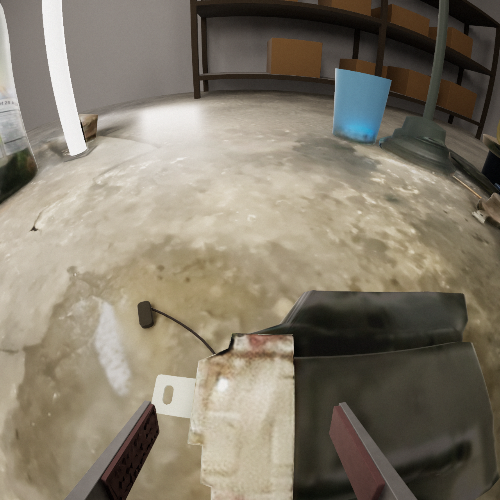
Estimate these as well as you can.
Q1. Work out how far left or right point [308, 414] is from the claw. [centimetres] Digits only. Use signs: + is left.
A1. -3.7

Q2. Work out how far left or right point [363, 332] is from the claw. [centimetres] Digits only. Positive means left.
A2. -8.8

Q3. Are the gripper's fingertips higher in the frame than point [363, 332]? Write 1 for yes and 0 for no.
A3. 0

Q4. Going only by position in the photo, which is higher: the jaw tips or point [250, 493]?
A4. the jaw tips

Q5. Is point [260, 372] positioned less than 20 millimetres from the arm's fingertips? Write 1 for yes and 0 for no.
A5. 0

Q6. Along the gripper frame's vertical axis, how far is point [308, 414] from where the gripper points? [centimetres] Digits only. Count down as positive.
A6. 1.0

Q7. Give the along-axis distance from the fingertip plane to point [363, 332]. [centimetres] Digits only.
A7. 6.7

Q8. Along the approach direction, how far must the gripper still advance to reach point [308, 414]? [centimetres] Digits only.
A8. 2.0

